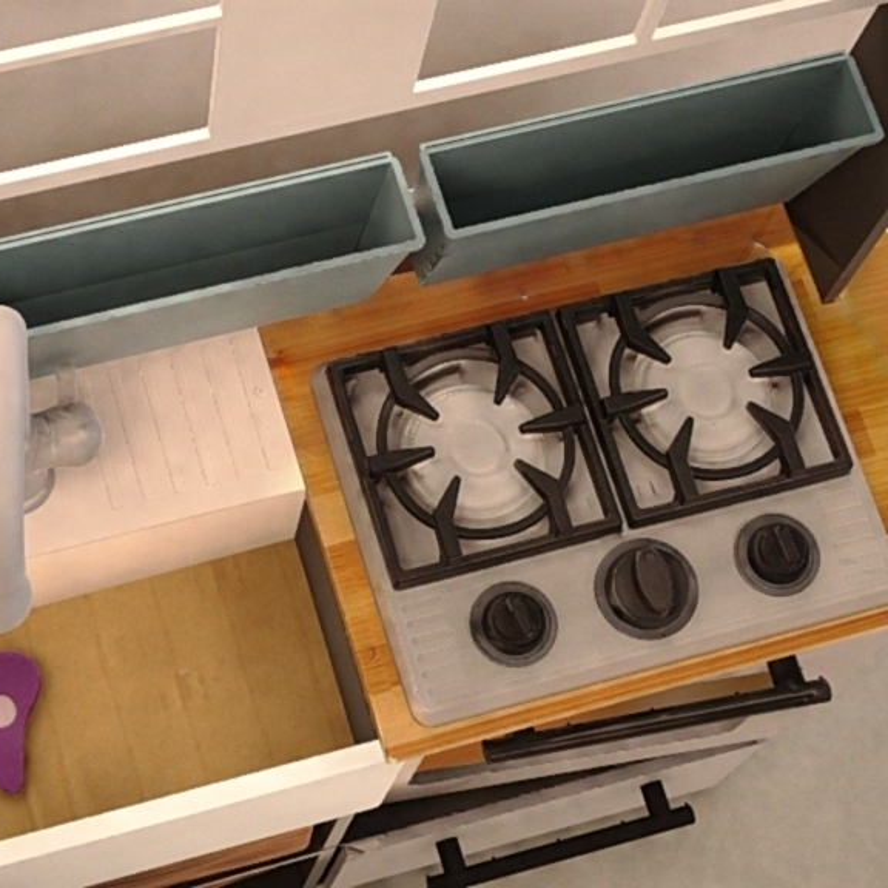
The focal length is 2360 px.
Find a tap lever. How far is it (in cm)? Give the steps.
Position in the image: (80, 450)
Opposite edges: (46, 420), (94, 410)
Size in the image = √((94 - 46)² + (420 - 410)²) = 49 px
Physical size ≈ 2.7 cm
Depth = focal length × physical size / size in the image = 2360 × 2.7 / 49 = 130.0 cm
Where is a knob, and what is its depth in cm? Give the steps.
Position in the image: (503, 625)
Opposite edges: (481, 623), (547, 623)
Size in the image = 547 - 481 = 66 px
Physical size ≈ 3.6 cm
Depth = focal length × physical size / size in the image = 2360 × 3.6 / 66 = 128.7 cm
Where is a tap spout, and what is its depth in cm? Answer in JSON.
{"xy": [2, 606], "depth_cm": 112.6}
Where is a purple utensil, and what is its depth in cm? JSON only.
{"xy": [17, 680], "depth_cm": 138.0}
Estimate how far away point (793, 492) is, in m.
1.348
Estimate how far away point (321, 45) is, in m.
1.091
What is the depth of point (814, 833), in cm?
183.7
